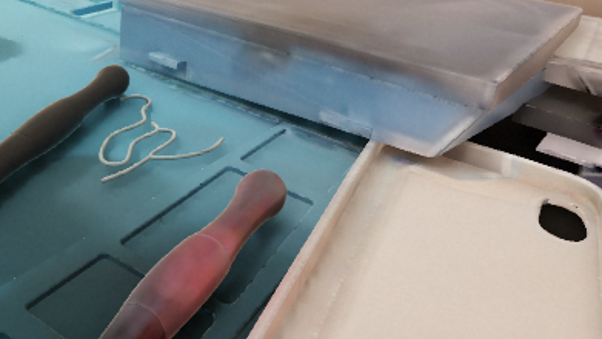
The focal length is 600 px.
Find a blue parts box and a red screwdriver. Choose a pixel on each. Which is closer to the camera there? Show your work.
Blue parts box: pixel (391, 122), depth ≈ 22.4 cm
Red screwdriver: pixel (165, 307), depth ≈ 13.2 cm
Depths: 13.2 < 22.4
Answer: red screwdriver
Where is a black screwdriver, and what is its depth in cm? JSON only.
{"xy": [50, 127], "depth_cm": 20.9}
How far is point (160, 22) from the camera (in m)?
0.280
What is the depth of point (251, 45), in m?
0.257
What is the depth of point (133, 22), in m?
0.291
